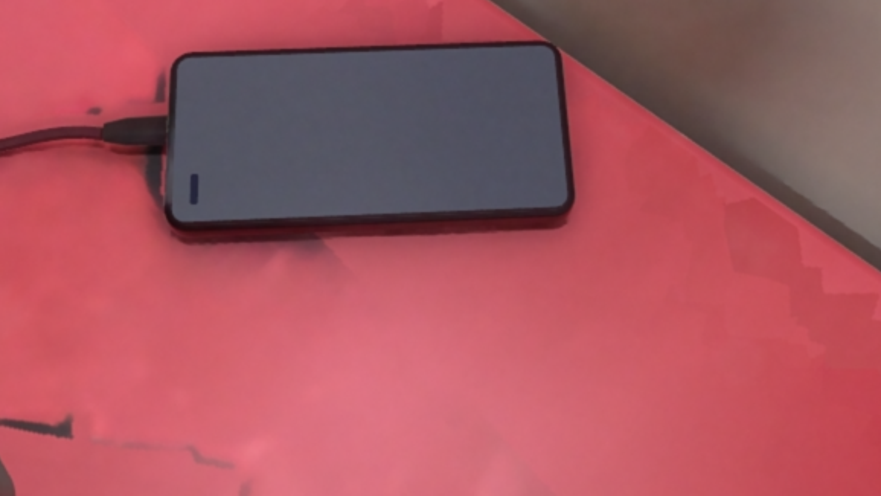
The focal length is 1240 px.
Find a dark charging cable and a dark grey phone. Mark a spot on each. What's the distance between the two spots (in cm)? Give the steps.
Dark charging cable: pixel (127, 135), depth ≈ 47.9 cm
Dark grey phone: pixel (278, 151), depth ≈ 47.5 cm
Gap across the image ≈ 5.9 cm
Depth gap = 47.9 - 47.5 = 0.4 cm
Straight-line distance = √(gap across the image² + depth gap²) = √(5.9² + 0.4²) = 5.9 cm
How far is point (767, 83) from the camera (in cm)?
46.0
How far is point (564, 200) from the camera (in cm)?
47.0
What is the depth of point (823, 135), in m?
0.463
